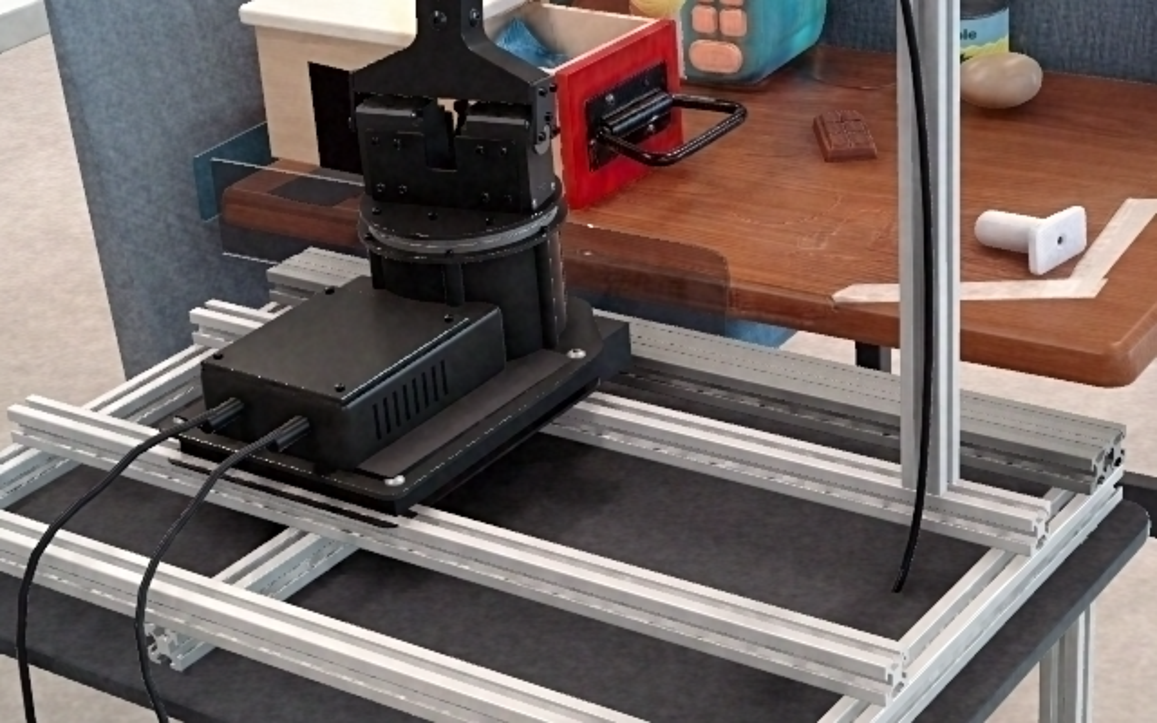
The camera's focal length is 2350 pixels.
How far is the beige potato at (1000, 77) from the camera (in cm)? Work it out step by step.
Physical size ≈ 3.5 cm
Opposite edges: (1000, 52), (1000, 107)
Apparent size = 107 - 52 = 55 px
Depth = focal length * physical size / apparent size = 2350 * 3.5 / 55 = 149.5 cm
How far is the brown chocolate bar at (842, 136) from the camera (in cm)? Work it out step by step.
Physical size ≈ 3.3 cm
Opposite edges: (817, 138), (869, 134)
Apparent size = sqrt((869 - 817)^2 + (138 - 134)^2) = 52 px
Depth = focal length * physical size / apparent size = 2350 * 3.3 / 52 = 149.1 cm
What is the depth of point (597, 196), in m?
1.417
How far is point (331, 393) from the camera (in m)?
1.043
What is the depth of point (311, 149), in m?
1.502
